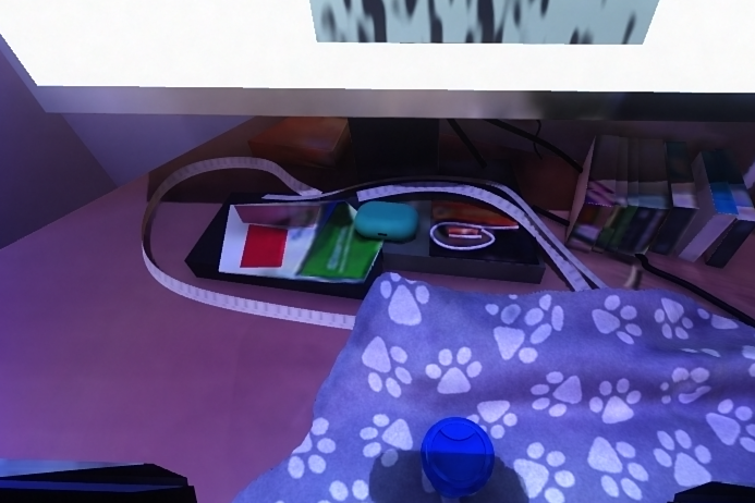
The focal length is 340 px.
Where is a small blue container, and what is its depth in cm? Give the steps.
Location: (459, 470)
Opposite edges: (424, 469), (491, 443)
Size in pixels = sqrt((491 - 424)^2 + (469 - 443)^2) = 72 px
True size: about 3.8 cm
Depth = focal length * true size / size in pixels = 340 * 3.8 / 72 = 17.9 cm
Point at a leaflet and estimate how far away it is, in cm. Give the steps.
Location: (271, 244)
Opposite edges: (224, 235), (383, 244)
Size in pixels = sqrt((383 - 224)^2 + (244 - 235)^2) = 159 px
True size: about 15.6 cm
Depth = focal length * true size / size in pixels = 340 * 15.6 / 159 = 33.4 cm
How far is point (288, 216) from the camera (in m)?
0.348
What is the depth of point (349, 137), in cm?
50.5
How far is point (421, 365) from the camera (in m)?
0.222
